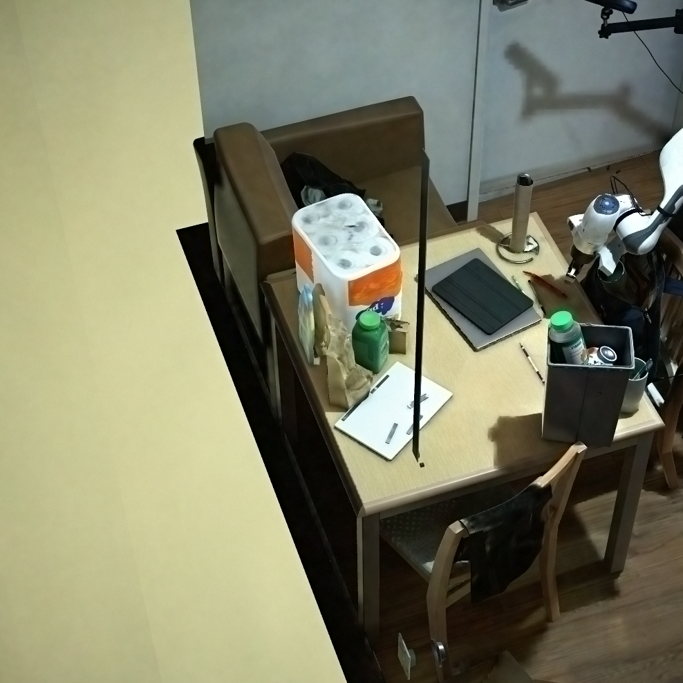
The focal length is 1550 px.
Q1. Measure the straight-line distance from the black cloth at pixel (x=498, y=552) to the dark rectangular slab at pixel (x=457, y=288).
A1. They're about 2.9 ft apart.

Q2. How far off is the brown tube at pixel (x=522, y=200) from whoever took this picture?
A2. The depth is 15.1 ft.

Q3. Distance of the dark rectangular slab at pixel (x=457, y=288) from the lens?
A3. Maybe 15.2 ft.

Q4. How far into the scene is the black cloth at pixel (x=498, y=552), counting from the camera?
A4. Roughly 13.6 ft from the viewpoint.

Q5. Is distance camera to point (x=345, y=162) smaller than 30 ft? Reply YES or NO.
A5. YES.

Q6. Work out how far point (x=589, y=140) is from the camera's viewpoint.
A6. The depth is 19.7 ft.

Q7. Point (x=428, y=363) — depth?
A7. About 14.7 ft from the camera.

Q8. what depth is the flat white slab at pixel (x=363, y=423) at
A8. The depth is 14.2 ft.

